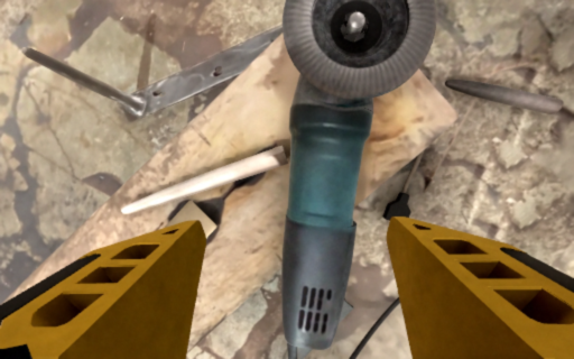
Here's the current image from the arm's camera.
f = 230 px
The distance from the camera to the power cord comes out to 14 inches.
From the fingertips, the distance to the tapered grey rod at [543, 101] comes to 17 inches.
Distance from the fingertips to the teal angle grinder at [321, 270]: 4 inches.
Ignoring sideways offset, the metal bracket bar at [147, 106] is ahead of the fingertips along the approach axis by 12 inches.
